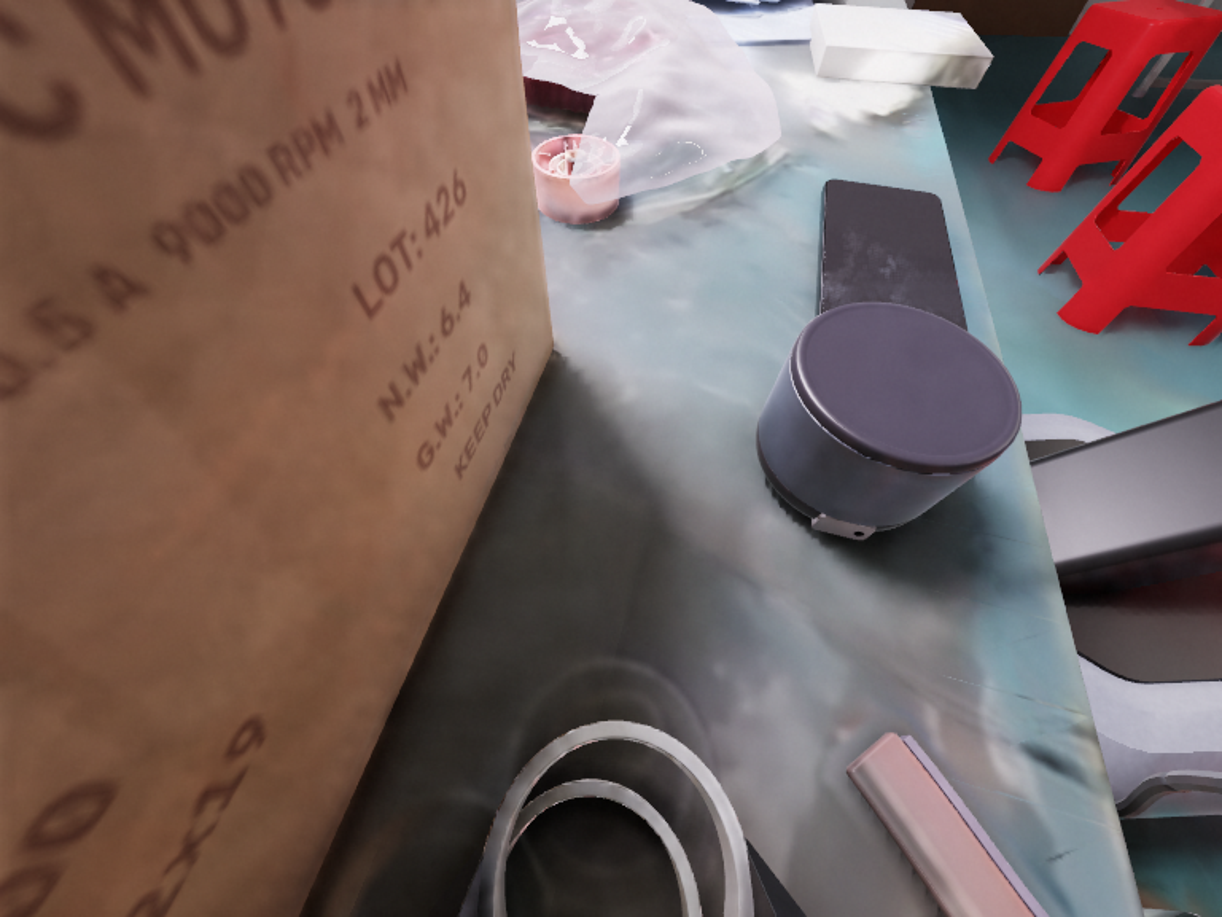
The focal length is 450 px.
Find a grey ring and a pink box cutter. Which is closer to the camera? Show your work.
Grey ring: at (716, 807), depth ≈ 10.0 cm
Pink box cutter: at (969, 854), depth ≈ 12.3 cm
Depths: 10.0 < 12.3
Closer: grey ring
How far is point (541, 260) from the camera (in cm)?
18.6
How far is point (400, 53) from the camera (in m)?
0.085
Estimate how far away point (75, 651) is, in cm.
5.5
